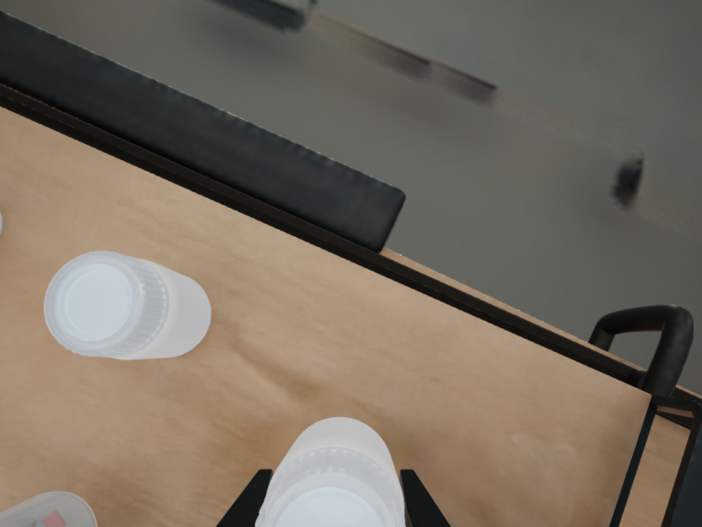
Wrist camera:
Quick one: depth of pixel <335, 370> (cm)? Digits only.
19.4
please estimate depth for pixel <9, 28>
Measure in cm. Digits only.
37.2
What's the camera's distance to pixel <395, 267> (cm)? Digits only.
33.1
